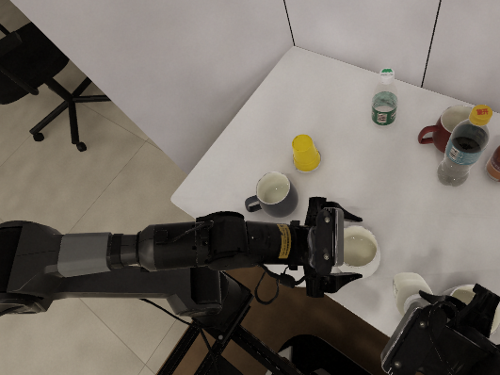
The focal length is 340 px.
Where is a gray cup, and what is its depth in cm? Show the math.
Position in the image: (284, 193)
Endpoints: (256, 186), (293, 211)
Apparent size = sqrt((293 - 256)**2 + (211 - 186)**2) = 45 px
Physical size ~ 10.5 cm
Depth = focal length * physical size / apparent size = 340 * 10.5 / 45 = 79.3 cm
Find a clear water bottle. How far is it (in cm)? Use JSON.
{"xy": [385, 89], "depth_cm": 73.8}
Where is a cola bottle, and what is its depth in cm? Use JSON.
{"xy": [458, 158], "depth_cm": 64.4}
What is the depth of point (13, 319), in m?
1.635
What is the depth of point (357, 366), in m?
1.101
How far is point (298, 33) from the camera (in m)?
1.010
